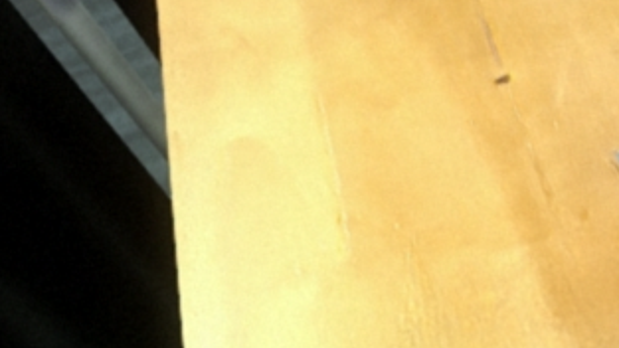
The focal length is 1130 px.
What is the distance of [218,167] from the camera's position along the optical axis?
19.30 inches

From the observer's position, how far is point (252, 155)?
0.487 meters

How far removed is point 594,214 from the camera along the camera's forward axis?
0.404m

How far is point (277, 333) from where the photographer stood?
1.399ft

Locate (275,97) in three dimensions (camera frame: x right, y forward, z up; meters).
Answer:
(-0.015, 0.503, 0.034)

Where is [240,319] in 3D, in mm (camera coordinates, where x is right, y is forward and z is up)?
(-26, 437, -55)

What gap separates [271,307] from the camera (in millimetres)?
434

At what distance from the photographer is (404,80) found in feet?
1.574

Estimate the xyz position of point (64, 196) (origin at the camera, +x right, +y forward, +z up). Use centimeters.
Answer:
(-21.3, 100.9, -1.9)

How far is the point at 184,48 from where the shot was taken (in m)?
0.547

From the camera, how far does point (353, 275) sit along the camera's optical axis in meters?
0.429

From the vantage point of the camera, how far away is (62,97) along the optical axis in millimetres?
1036
